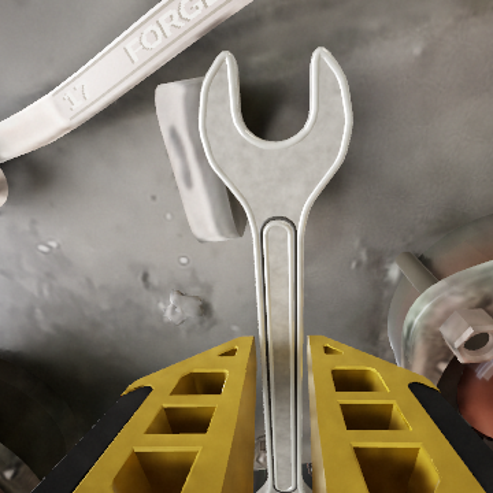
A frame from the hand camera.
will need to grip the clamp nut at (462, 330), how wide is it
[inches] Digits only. 0.6
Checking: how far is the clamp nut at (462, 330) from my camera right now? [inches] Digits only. 3.5
